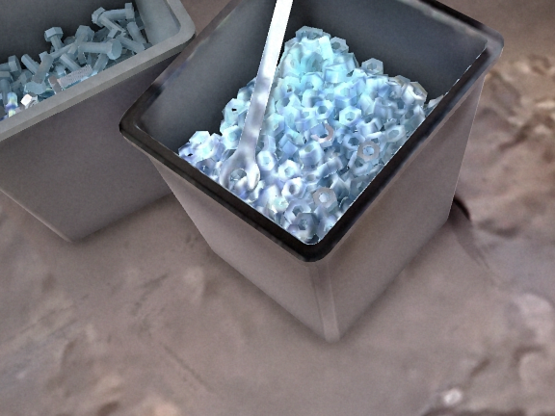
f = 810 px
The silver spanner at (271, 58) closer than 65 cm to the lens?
yes
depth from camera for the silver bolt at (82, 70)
44.5 cm
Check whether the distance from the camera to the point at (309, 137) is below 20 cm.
no
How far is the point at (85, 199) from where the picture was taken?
43.7 cm
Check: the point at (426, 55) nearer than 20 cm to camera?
no
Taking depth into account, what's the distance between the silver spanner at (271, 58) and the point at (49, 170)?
12.5 cm
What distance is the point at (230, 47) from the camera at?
37.6 cm
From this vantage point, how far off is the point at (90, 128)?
38.7 cm
